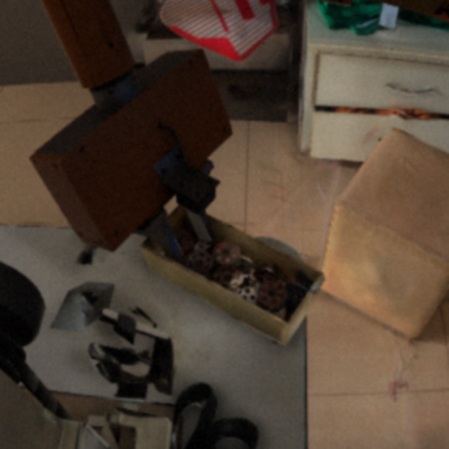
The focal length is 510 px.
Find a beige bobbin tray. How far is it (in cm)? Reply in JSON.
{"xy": [252, 245], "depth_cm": 46.0}
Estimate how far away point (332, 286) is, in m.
1.320
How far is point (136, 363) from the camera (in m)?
0.377
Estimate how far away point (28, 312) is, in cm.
23.7
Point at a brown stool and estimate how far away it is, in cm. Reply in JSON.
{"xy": [433, 191], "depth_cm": 107.6}
